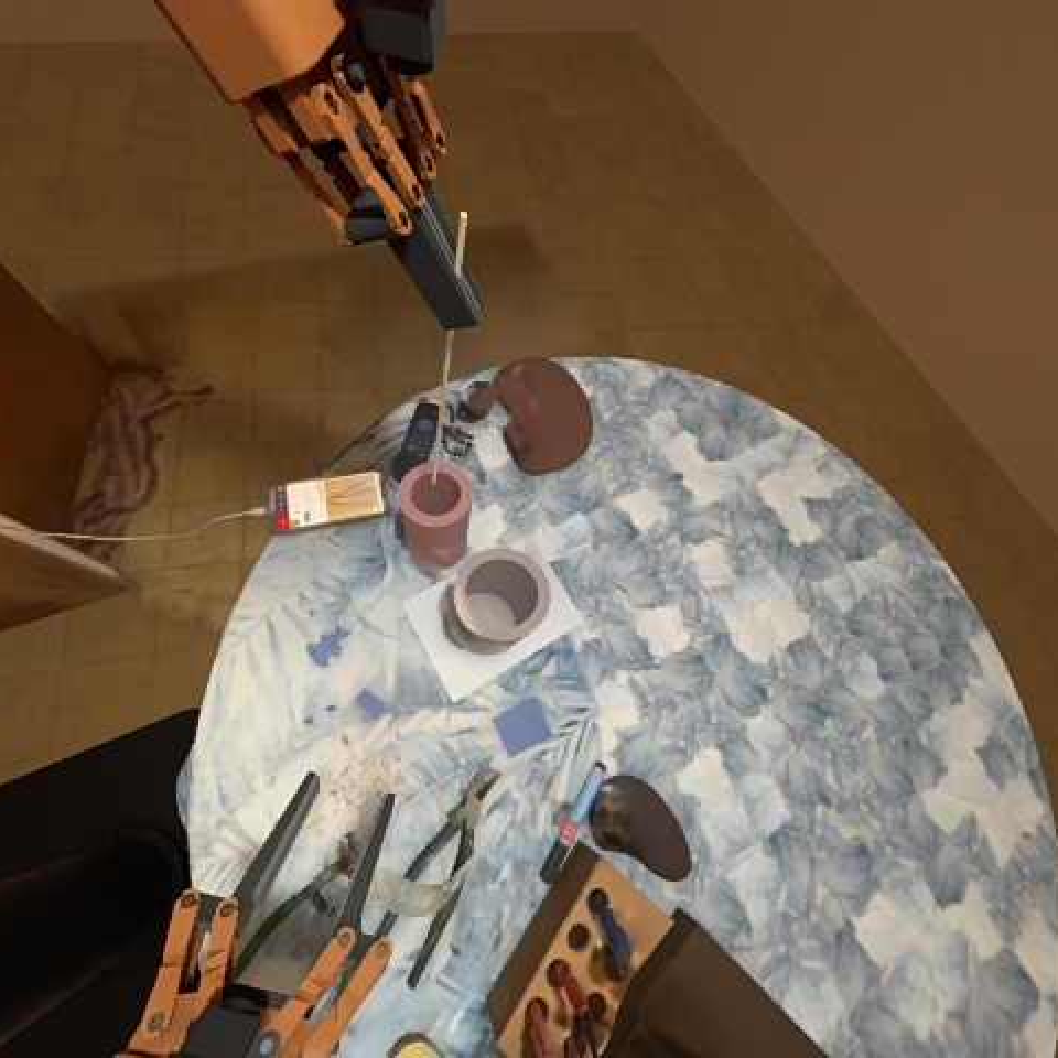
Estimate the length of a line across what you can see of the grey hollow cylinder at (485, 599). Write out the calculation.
Actual span: about 10.2 cm
Endpoints: (452, 589), (544, 618)
Span in pixels = sqrt((544 - 452)^2 + (618 - 589)^2) = 96 px
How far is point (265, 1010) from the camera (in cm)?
21.2
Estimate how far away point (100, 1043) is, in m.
0.666
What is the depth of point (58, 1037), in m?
0.662
